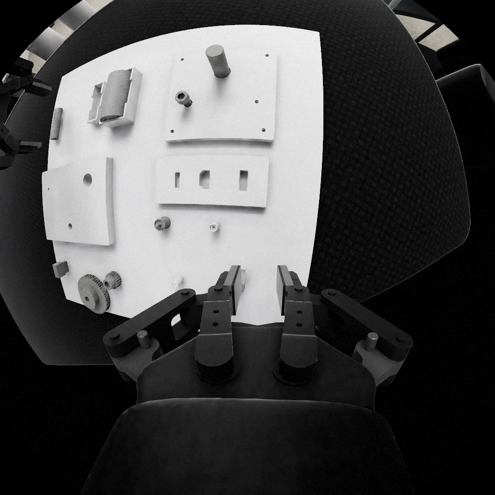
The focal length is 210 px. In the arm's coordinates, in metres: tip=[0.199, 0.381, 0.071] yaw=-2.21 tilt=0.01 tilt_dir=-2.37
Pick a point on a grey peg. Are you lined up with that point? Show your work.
Grey peg: pixel (216, 56)
Spot straight below the gripper: (258, 254)
Error right in the image: about -0.031 m
Error up in the image: about 0.185 m
Image right, in the arm's axes = (cos(yaw), sin(yaw)) = (cos(-2.21), sin(-2.21)) = (-0.597, -0.803)
Image up, in the arm's axes = (-sin(yaw), cos(yaw)) = (0.803, -0.597)
Move = error right * image right + error up * image up = -0.031 * (-0.597, -0.803) + 0.185 * (0.803, -0.597) = (0.167, -0.086) m
Target = tip + move = (0.199, 0.381) + (0.167, -0.086) = (0.366, 0.295) m
Length of the move = sqrt(0.167^2 + (-0.086)^2) = 0.188 m
Lined up (within 0.02 m)? 0.188 >= 0.02, so no
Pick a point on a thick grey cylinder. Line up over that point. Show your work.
Thick grey cylinder: pixel (119, 96)
Spot straight below the gripper: (258, 254)
Error right in the image: about -0.141 m
Error up in the image: about 0.181 m
Image right, in the arm's axes = (cos(yaw), sin(yaw)) = (cos(-2.21), sin(-2.21)) = (-0.597, -0.803)
Image up, in the arm's axes = (-sin(yaw), cos(yaw)) = (0.803, -0.597)
Move = error right * image right + error up * image up = -0.141 * (-0.597, -0.803) + 0.181 * (0.803, -0.597) = (0.230, 0.005) m
Target = tip + move = (0.199, 0.381) + (0.230, 0.005) = (0.429, 0.386) m
Length of the move = sqrt(0.230^2 + 0.005^2) = 0.230 m
Lined up before the move (within 0.02 m)? 0.230 >= 0.02, so no
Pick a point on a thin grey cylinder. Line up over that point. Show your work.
Thin grey cylinder: pixel (54, 135)
Spot straight below the gripper: (258, 254)
Error right in the image: about -0.282 m
Error up in the image: about 0.179 m
Image right, in the arm's axes = (cos(yaw), sin(yaw)) = (cos(-2.21), sin(-2.21)) = (-0.597, -0.803)
Image up, in the arm's axes = (-sin(yaw), cos(yaw)) = (0.803, -0.597)
Move = error right * image right + error up * image up = -0.282 * (-0.597, -0.803) + 0.179 * (0.803, -0.597) = (0.312, 0.120) m
Target = tip + move = (0.199, 0.381) + (0.312, 0.120) = (0.511, 0.501) m
Length of the move = sqrt(0.312^2 + 0.120^2) = 0.334 m
Lined up before the move (within 0.02 m)? 0.334 >= 0.02, so no
